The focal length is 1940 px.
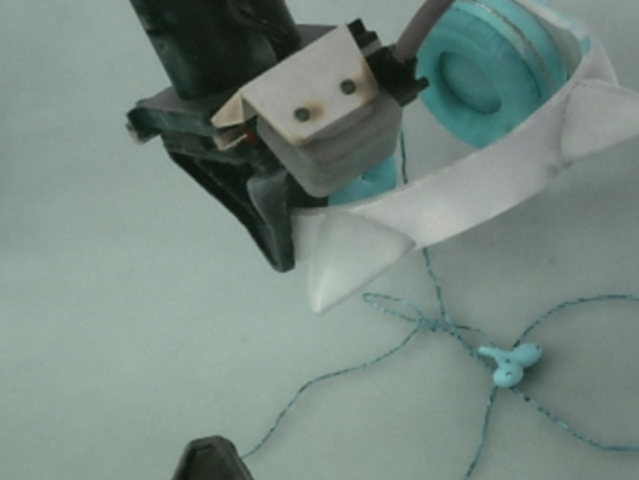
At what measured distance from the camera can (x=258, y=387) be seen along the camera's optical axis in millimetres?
972

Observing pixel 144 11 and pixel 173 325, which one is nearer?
pixel 144 11

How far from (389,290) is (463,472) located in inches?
4.80

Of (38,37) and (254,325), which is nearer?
(254,325)

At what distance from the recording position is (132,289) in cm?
102.9

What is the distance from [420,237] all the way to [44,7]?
1.492ft

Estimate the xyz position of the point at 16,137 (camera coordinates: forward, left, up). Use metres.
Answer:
(1.122, 0.174, 0.059)

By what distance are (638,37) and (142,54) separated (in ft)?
0.951

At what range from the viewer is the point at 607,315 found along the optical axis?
96.8cm

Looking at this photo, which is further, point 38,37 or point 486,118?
point 38,37

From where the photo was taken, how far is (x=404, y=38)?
0.718m

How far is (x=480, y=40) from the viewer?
0.903 m

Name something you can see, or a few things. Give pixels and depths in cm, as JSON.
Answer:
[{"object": "teal wired earphones", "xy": [512, 377], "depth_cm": 93.0}]

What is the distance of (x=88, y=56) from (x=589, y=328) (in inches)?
14.48

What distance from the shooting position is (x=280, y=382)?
972mm

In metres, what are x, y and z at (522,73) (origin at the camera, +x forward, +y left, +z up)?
(0.903, -0.094, 0.077)

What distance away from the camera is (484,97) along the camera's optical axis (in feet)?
3.099

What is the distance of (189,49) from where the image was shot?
30.72 inches
